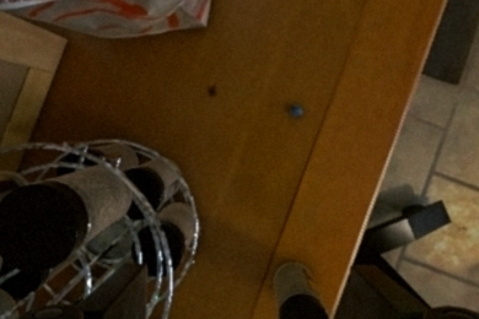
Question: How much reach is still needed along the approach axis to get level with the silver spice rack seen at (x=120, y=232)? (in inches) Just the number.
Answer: 11.9

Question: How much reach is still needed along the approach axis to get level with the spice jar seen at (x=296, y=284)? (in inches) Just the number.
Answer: 9.9

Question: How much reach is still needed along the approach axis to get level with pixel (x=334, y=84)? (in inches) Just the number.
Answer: 11.3

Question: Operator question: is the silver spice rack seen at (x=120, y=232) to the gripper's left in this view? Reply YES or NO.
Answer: YES

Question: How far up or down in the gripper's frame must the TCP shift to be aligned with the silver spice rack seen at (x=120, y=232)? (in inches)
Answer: down by 1.6

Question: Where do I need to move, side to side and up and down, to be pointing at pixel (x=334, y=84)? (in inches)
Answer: right by 4.1, up by 4.8

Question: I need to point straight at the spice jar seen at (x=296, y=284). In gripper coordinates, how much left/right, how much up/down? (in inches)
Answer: right by 2.0, down by 3.0

